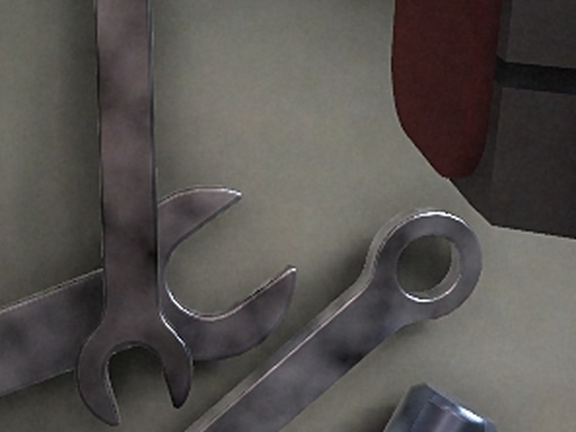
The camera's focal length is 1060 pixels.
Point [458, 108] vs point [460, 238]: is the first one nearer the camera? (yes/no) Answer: yes
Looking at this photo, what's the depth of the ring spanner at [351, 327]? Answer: 19.0 centimetres
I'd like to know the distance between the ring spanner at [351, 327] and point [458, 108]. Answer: 7.9 centimetres
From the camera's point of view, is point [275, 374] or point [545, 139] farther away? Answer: point [275, 374]
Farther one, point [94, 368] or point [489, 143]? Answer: point [94, 368]
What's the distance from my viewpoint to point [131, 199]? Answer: 18.2 centimetres
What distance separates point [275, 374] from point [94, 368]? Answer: 3.2 centimetres
